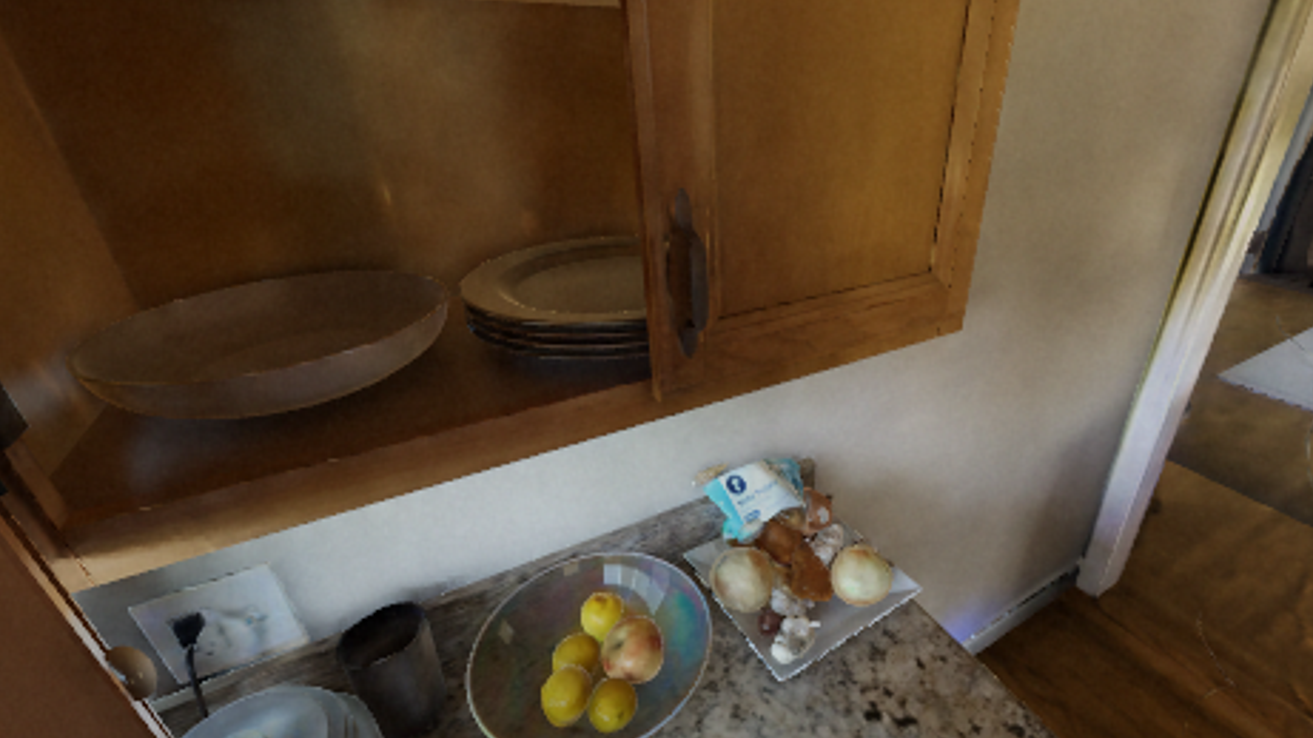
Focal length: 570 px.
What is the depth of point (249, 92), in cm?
49.9
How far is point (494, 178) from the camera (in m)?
0.621
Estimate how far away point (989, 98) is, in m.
0.505
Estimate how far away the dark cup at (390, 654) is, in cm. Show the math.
True size ~ 16.0 cm
Endpoints: (370, 613), (427, 726)
Apparent size = sqrt((427 - 370)**2 + (726 - 613)**2) = 127 px
Depth = focal length * true size / apparent size = 570 * 16.0 / 127 = 71.8 cm
